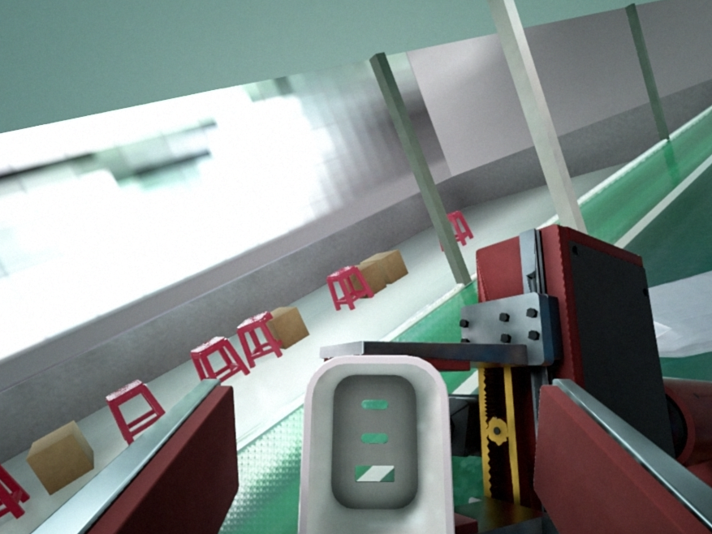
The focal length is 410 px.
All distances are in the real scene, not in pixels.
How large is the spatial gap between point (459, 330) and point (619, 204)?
996 millimetres

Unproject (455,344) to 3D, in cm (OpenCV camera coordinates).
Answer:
(3.1, 2.4, 12.7)

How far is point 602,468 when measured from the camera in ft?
0.191

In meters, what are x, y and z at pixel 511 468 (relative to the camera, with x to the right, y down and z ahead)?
(0.059, 0.076, 0.151)

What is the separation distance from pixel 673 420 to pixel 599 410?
6.50 inches

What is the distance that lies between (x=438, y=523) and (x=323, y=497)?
3.3cm

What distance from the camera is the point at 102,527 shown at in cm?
4.6

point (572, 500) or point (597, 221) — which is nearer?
point (572, 500)

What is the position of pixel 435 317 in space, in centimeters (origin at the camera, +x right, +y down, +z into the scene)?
(24.6, 15.8, 125.2)

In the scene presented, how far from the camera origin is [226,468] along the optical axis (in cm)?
7.9

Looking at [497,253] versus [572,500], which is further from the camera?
[497,253]

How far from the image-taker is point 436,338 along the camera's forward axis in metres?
1.098

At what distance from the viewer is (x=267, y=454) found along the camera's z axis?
2.933ft

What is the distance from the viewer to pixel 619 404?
6.15 inches

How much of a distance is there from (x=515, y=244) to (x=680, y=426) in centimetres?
12.4

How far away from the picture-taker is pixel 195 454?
6.5 centimetres

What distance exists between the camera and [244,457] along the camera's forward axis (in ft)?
3.030

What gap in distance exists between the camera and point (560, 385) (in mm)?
79

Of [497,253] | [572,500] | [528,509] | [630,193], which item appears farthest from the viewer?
[630,193]

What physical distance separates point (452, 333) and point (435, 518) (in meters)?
1.035

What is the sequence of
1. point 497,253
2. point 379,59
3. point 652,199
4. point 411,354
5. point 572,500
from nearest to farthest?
point 572,500
point 411,354
point 497,253
point 379,59
point 652,199

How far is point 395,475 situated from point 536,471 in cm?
5.4

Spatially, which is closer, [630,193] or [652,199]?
[652,199]
